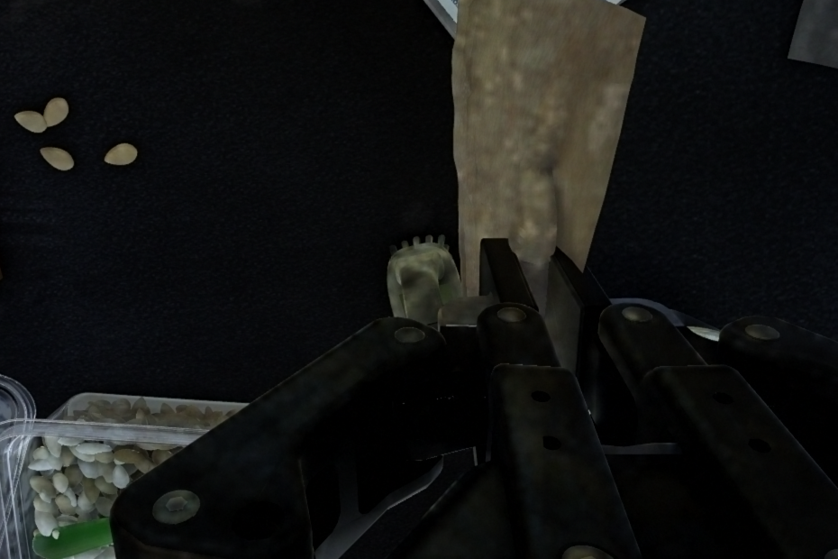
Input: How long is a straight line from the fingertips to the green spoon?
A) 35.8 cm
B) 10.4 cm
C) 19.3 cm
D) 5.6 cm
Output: A
